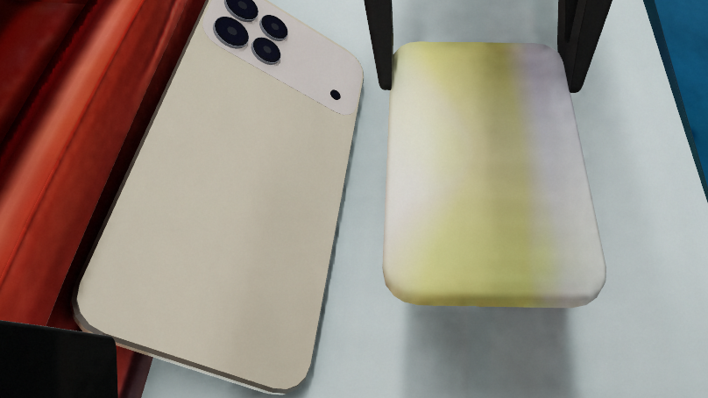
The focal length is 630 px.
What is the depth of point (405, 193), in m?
0.163
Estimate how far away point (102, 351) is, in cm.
8.6
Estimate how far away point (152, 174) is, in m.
0.209
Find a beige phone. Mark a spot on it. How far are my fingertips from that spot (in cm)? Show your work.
Where the fingertips would meet: pixel (424, 383), depth: about 9.1 cm
Beige phone: pixel (254, 112), depth: about 24.8 cm
Ahead = object depth - fingertip depth = 24.8 - 9.1 = 15.7 cm
Right of the fingertips: about -6.1 cm
Down from the fingertips: about -5.8 cm
Total distance = sqrt(ahead^2 + right^2 + down^2) = sqrt(15.7^2 + (-6.1)^2 + (-5.8)^2) = 17.8 cm
